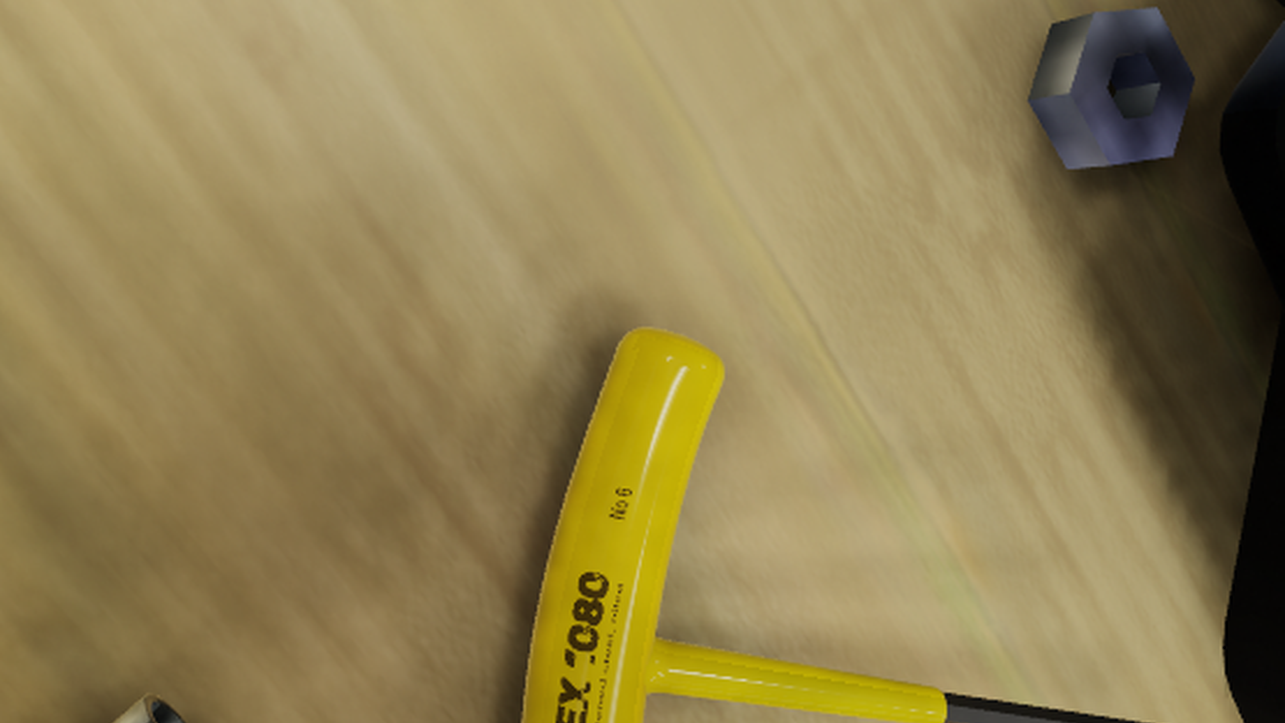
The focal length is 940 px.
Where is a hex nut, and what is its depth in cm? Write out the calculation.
Location: (1151, 123)
Edge pixels: (1100, 11), (1121, 164)
Size in the image = sqrt((1121 - 1100)^2 + (164 - 11)^2) = 154 px
True size: about 2.4 cm
Depth = focal length * true size / size in the image = 940 * 2.4 / 154 = 14.6 cm
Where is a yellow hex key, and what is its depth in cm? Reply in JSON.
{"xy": [582, 631], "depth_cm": 11.0}
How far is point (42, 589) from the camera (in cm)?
10.6
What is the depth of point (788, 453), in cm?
13.9
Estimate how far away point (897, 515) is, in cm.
14.6
